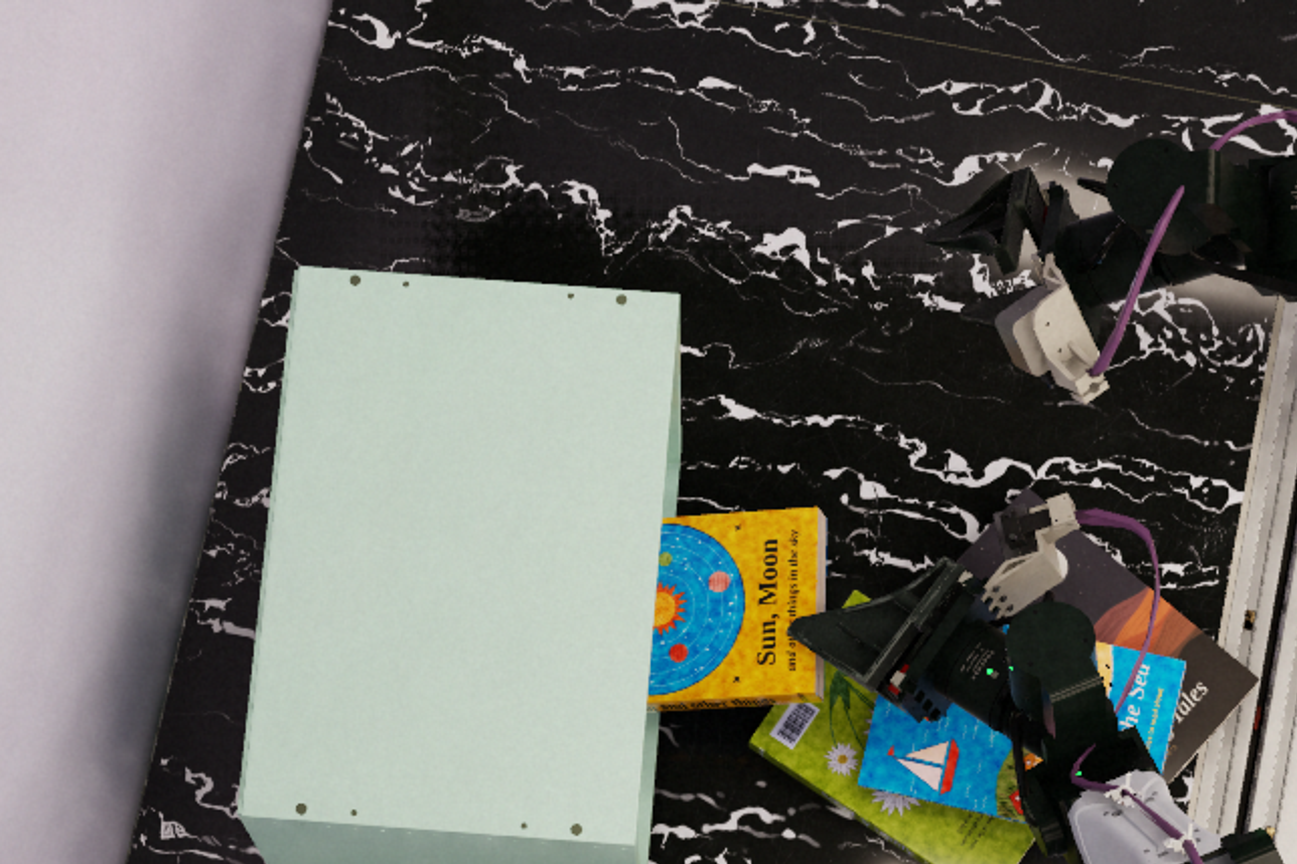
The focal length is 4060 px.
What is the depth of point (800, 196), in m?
2.894
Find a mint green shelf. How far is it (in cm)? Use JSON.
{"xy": [385, 583], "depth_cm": 245.9}
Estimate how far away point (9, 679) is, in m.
2.310
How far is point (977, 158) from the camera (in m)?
2.903
